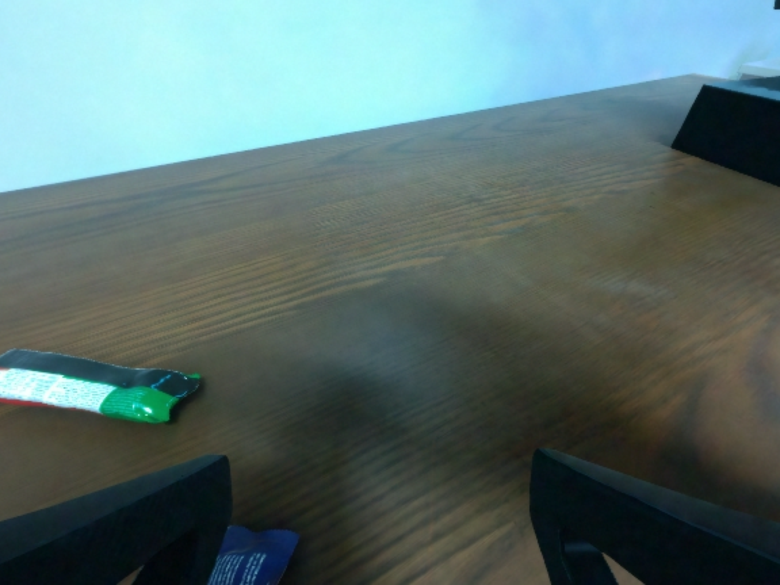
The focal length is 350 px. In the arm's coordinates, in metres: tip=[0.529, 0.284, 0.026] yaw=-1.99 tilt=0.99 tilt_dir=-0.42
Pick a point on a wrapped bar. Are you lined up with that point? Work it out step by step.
Wrapped bar: pixel (48, 379)
Spot straight below the gripper: (382, 582)
Offset right in the picture: about -0.185 m
Offset up in the picture: about 0.083 m
Picture right, in the arm's axes = (cos(yaw), sin(yaw)) = (cos(-1.99), sin(-1.99)) = (-0.407, -0.913)
Picture up, in the arm's axes = (-sin(yaw), cos(yaw)) = (0.913, -0.407)
Move = offset right * picture right + offset up * picture up = -0.185 * (-0.407, -0.913) + 0.083 * (0.913, -0.407) = (0.151, 0.135) m
Target = tip + move = (0.529, 0.284) + (0.151, 0.135) = (0.680, 0.419) m
Distance to move = sqrt(0.151^2 + 0.135^2) = 0.203 m
Lined up (within 0.02 m)? 0.203 >= 0.02, so no
